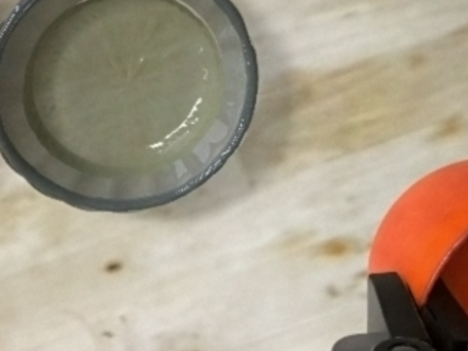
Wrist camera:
The up/down move of the end effector in its own frame that lines it up with the small dish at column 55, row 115 is 3.2 centimetres up.
The z-distance from the camera to the small dish is 26.5 centimetres.
To grasp the small dish, the jaws have to slide left.
